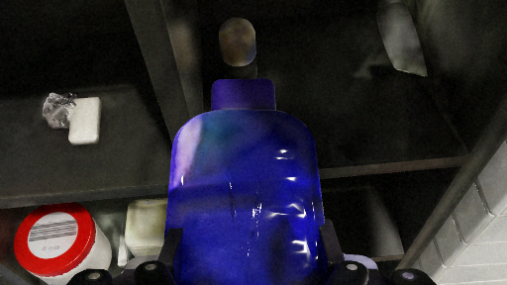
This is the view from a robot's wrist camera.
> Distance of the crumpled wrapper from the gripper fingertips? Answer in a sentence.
The gap from the gripper tips to the crumpled wrapper is around 29.9 centimeters.
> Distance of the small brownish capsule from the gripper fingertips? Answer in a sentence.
The gap from the gripper tips to the small brownish capsule is around 24.5 centimeters.
